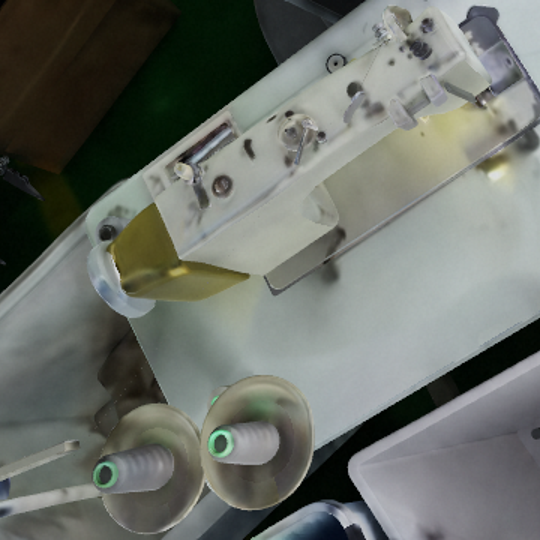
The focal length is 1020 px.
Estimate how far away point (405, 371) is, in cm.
142.7
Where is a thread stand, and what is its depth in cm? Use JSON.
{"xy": [272, 396], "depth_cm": 117.8}
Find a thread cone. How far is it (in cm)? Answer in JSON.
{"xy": [147, 467], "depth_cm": 116.4}
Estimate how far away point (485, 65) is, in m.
1.407
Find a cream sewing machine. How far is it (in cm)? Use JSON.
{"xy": [398, 141], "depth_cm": 145.3}
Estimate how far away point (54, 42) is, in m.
2.272
